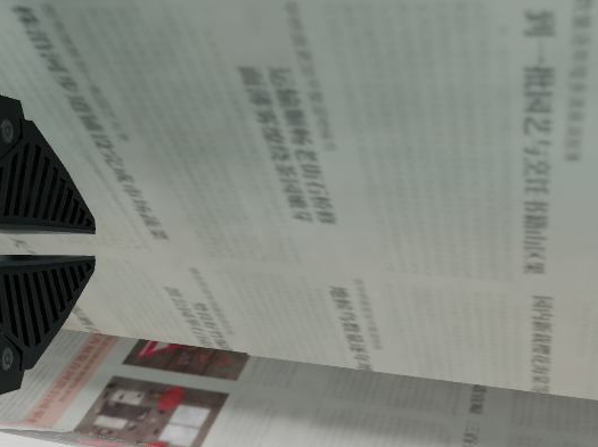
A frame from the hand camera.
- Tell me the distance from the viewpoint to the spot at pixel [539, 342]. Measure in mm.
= 251
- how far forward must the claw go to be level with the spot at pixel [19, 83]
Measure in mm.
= 9
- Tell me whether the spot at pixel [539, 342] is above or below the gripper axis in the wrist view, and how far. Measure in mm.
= down 35
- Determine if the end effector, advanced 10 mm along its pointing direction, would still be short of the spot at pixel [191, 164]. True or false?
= True
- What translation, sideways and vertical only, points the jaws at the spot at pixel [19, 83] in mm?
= left 12, up 48
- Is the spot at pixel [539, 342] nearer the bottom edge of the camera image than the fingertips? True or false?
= True
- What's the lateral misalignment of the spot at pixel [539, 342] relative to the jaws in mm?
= right 152
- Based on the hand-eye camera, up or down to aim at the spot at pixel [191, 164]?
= up
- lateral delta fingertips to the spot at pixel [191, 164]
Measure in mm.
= right 37
